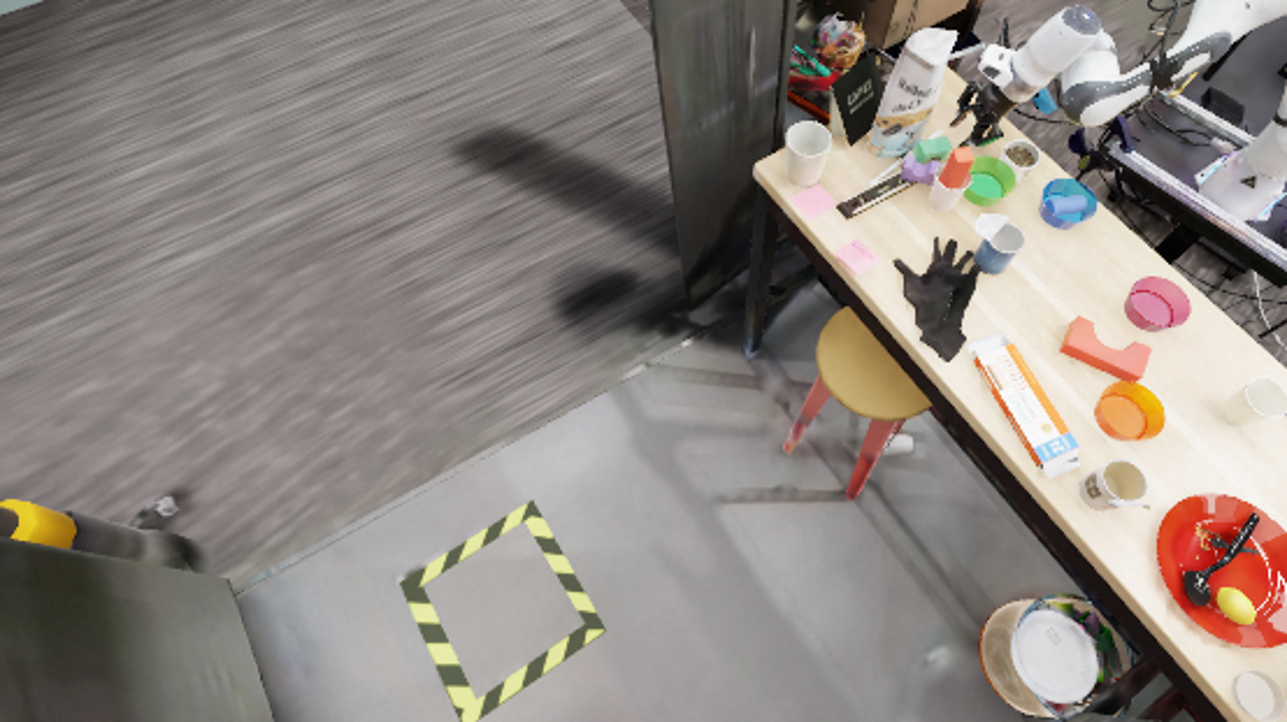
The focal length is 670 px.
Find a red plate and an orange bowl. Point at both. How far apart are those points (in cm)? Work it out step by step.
Red plate: pixel (1188, 523), depth ~ 120.8 cm
Orange bowl: pixel (1134, 407), depth ~ 130.8 cm
Gap in the image plane ~ 20.5 cm
Depth gap = 130.8 - 120.8 = 10.0 cm
Distance = sqrt(gap in the image plane**2 + depth gap**2) = sqrt(20.5**2 + 10.0**2) = 22.8 cm
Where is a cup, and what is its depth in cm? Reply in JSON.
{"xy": [1262, 395], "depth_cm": 126.9}
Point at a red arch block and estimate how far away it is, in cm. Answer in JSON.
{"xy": [1083, 342], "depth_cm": 132.9}
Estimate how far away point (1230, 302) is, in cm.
251.0
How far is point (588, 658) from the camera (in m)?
2.045
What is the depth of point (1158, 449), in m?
1.274
